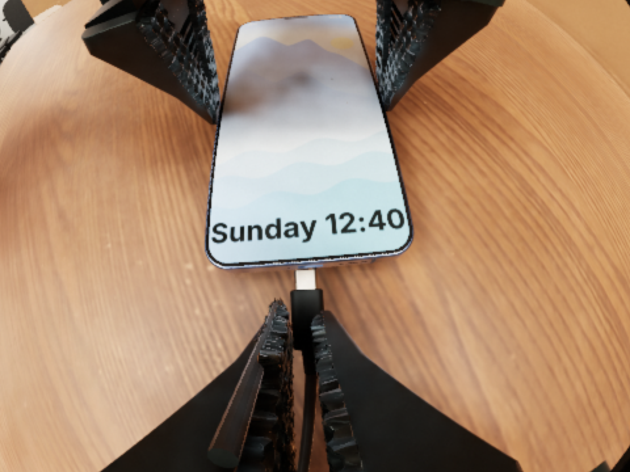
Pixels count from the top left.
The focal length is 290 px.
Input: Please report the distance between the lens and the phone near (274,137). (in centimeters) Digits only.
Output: 11.4
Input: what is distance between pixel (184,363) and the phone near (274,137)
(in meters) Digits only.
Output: 0.102
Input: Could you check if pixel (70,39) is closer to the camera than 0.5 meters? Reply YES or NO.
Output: YES.
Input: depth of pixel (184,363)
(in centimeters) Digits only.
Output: 10.6
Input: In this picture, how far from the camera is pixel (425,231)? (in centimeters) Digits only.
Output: 12.2
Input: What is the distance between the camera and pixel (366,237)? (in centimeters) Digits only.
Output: 9.9
